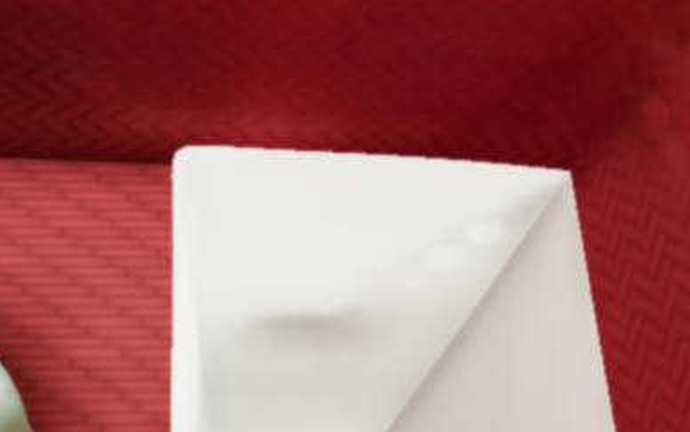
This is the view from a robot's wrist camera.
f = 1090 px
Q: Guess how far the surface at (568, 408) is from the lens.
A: about 0.247 m
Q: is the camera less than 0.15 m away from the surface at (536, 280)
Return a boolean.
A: false
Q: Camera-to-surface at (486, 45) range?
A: about 0.394 m
